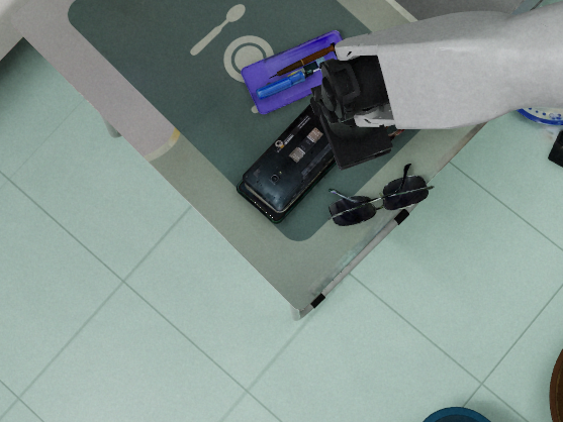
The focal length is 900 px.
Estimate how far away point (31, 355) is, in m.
1.743
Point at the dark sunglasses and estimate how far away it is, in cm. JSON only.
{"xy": [407, 192], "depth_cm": 117.9}
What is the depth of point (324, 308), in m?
1.726
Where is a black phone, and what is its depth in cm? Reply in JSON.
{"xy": [257, 203], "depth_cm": 119.8}
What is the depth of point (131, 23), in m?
1.280
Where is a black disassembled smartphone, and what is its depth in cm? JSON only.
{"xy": [302, 139], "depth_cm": 118.7}
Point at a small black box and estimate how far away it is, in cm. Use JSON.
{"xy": [562, 156], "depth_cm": 175.2}
